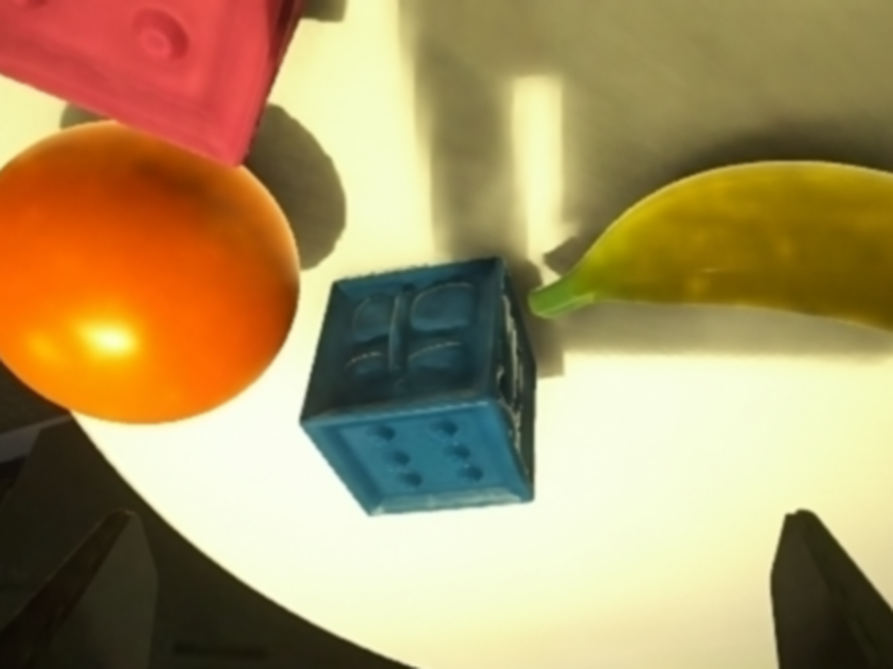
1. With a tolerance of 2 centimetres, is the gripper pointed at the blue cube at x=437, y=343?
no
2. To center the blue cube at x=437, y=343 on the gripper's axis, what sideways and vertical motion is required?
1.2 centimetres left, then 3.7 centimetres down
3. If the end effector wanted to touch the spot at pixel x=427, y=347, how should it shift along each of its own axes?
1.5 centimetres left, then 3.8 centimetres down, then 11.8 centimetres forward
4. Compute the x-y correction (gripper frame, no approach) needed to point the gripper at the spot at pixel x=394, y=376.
2.4 centimetres left, then 4.3 centimetres down
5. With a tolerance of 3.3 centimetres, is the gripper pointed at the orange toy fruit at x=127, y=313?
no
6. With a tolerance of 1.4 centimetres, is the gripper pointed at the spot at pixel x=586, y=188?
no
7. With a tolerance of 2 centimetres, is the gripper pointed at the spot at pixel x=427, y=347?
no
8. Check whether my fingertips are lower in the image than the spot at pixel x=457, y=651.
no
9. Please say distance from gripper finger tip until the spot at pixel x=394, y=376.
approximately 12.2 centimetres
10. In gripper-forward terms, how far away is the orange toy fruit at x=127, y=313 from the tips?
approximately 7.2 centimetres
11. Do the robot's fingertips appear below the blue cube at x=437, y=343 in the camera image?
yes
